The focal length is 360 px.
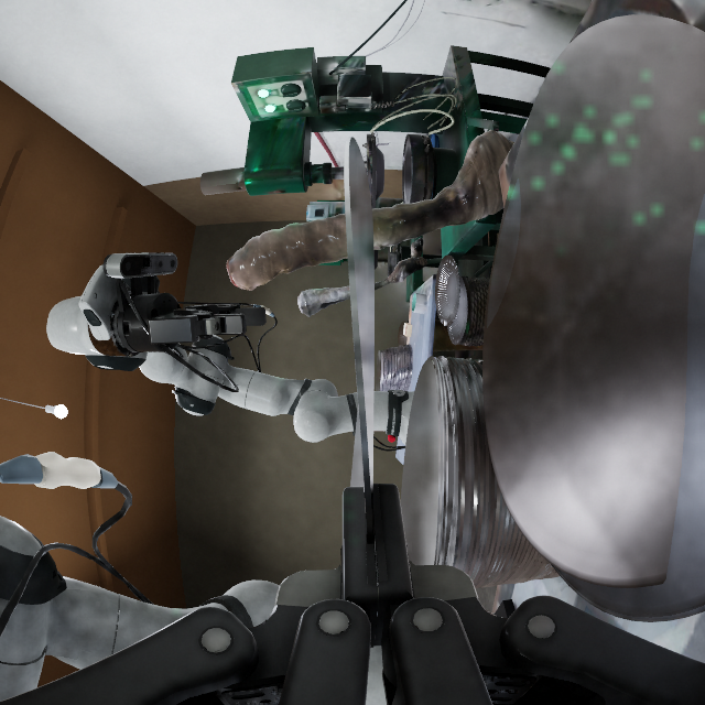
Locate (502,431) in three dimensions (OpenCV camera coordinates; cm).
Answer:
(8.9, 4.7, 19.5)

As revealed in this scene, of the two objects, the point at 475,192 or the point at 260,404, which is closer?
the point at 475,192

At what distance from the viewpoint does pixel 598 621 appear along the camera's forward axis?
1.45 inches

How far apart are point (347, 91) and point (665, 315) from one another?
1.012 metres

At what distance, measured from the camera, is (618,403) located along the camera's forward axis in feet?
0.334

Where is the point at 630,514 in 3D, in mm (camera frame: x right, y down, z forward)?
(92, 53, 83)

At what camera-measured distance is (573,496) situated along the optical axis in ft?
0.387

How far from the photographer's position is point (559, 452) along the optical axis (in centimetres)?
13.6

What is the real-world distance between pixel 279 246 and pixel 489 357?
19.31 inches

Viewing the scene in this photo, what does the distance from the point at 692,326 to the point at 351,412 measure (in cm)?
86.8

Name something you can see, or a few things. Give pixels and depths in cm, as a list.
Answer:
- thick dark grey disc (418, 177): 83.9 cm
- flat round disc (354, 269): 6.9 cm

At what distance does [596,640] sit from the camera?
0.033 m

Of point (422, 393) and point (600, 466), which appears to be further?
point (422, 393)

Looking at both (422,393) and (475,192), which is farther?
(475,192)

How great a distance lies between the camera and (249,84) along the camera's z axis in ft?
2.341

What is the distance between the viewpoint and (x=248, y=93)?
2.458 ft

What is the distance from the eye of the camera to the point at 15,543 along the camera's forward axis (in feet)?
0.521

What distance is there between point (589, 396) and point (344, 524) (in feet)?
0.360
